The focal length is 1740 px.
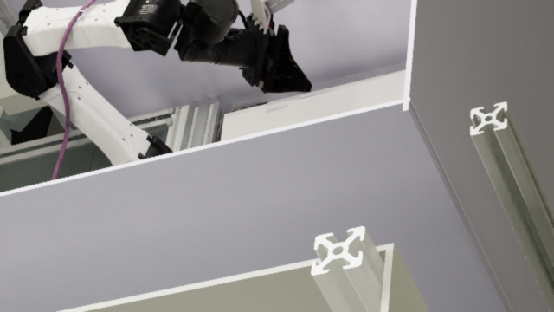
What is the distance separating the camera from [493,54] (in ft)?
5.74

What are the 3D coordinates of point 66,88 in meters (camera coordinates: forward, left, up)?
(2.703, 0.328, 0.104)

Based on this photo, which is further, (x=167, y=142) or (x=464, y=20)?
(x=167, y=142)

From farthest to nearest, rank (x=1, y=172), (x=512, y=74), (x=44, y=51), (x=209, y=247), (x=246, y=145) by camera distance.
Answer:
(x=1, y=172)
(x=44, y=51)
(x=512, y=74)
(x=209, y=247)
(x=246, y=145)

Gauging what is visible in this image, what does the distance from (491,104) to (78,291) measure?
0.44 meters

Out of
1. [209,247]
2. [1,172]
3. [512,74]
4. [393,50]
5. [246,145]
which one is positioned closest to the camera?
[246,145]

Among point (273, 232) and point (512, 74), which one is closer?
point (273, 232)

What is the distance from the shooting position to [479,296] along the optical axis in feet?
5.17

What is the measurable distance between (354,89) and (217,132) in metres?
0.27

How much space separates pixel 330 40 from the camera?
2.97 meters

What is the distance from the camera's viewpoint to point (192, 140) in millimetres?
3051

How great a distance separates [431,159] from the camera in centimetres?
144.9

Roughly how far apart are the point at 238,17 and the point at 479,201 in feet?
4.73

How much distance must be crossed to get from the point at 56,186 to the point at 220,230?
150 mm

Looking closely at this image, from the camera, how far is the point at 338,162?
1.48m

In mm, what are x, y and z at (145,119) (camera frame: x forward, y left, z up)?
(3127, 236, 66)

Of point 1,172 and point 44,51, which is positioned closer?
point 44,51

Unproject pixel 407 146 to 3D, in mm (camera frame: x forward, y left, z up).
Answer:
(1454, -109, 8)

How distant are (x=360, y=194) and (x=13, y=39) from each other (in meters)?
1.23

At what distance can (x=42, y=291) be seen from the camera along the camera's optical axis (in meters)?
1.64

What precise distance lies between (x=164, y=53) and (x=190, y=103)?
0.57 meters

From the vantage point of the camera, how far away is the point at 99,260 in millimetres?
1600

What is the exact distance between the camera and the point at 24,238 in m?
1.59
